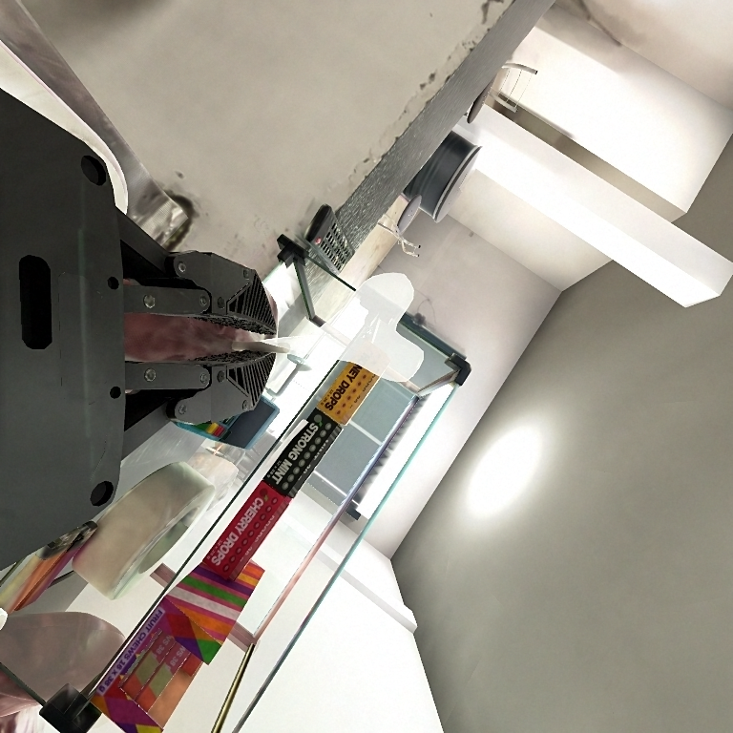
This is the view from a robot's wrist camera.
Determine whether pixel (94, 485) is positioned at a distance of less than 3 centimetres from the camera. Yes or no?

No.

